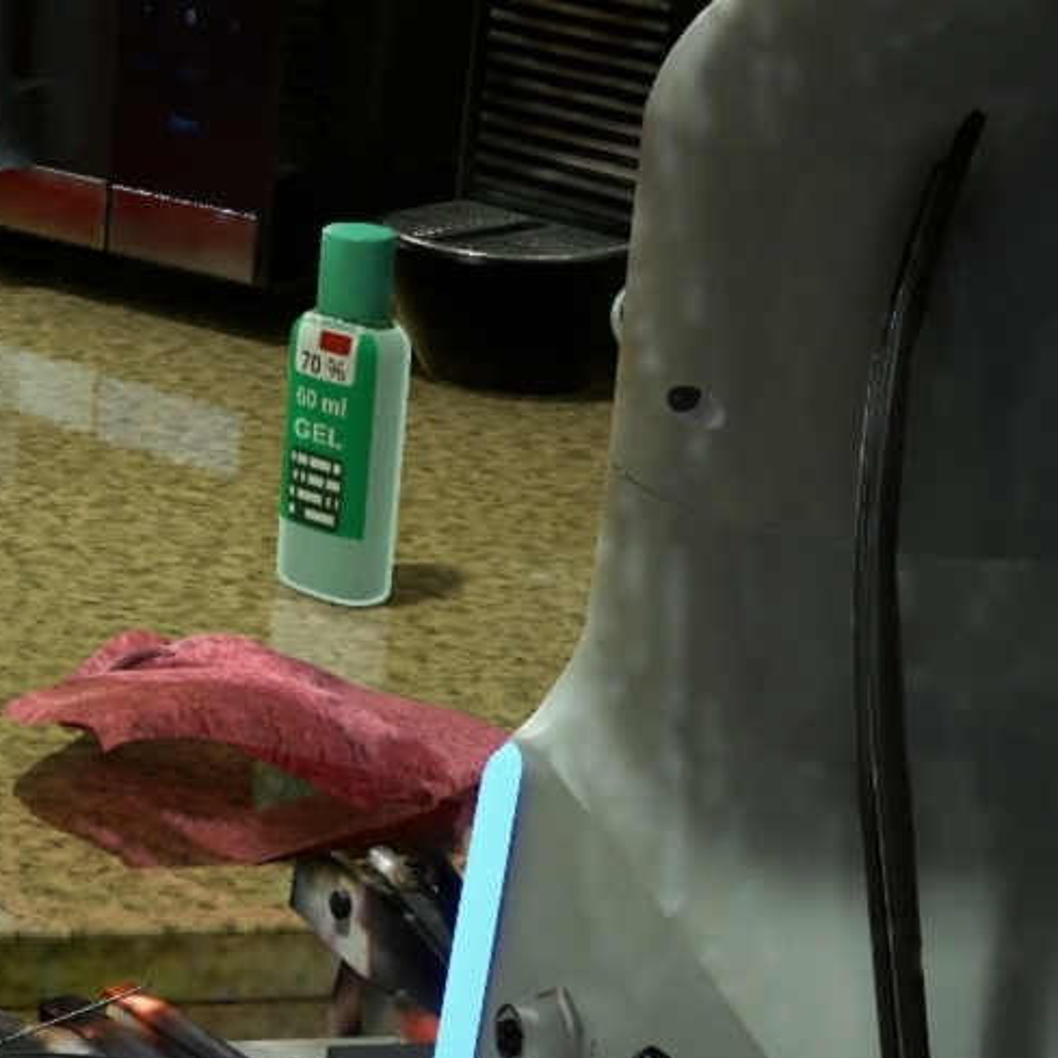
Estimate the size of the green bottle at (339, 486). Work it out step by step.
Physical size ≈ 8.8 cm
Edge pixels: (331, 601), (352, 320)
Size in the image = sqrt((352 - 331)^2 + (601 - 320)^2) = 282 px
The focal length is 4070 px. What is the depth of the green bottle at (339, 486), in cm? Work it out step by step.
Distance = focal length * physical size / size in the image = 4070 * 8.8 / 282 = 127.0 cm
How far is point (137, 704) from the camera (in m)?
1.019
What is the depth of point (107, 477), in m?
1.371
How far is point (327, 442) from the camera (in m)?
1.238
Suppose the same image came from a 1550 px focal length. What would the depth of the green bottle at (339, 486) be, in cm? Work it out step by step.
Distance = focal length * physical size / size in the image = 1550 * 8.8 / 282 = 48.4 cm
